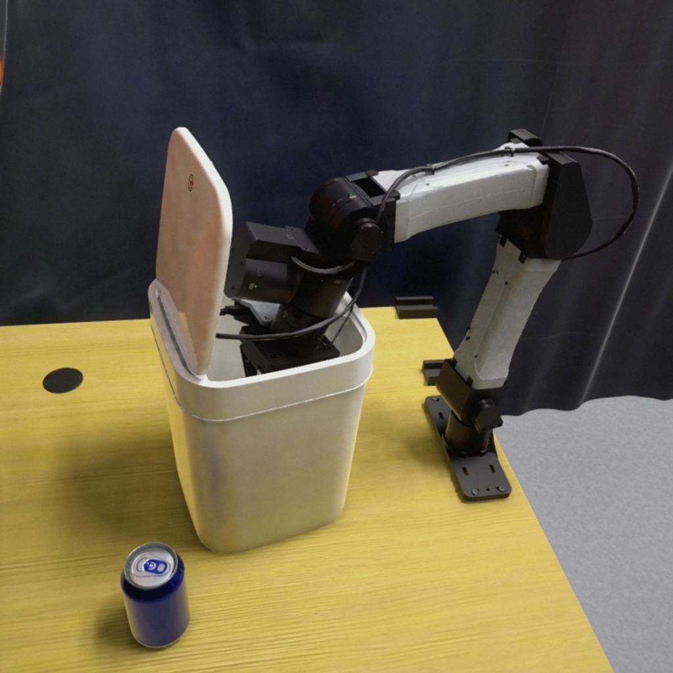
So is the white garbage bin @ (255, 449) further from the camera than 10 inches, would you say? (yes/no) Yes
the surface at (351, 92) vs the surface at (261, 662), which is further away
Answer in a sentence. The surface at (351, 92) is the more distant one.
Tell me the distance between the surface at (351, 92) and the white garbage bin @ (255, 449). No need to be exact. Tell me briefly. Best guess: 36 inches.
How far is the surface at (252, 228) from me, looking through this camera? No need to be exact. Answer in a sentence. Its depth is about 25 inches.
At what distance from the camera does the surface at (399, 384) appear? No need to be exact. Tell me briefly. 43 inches, roughly.
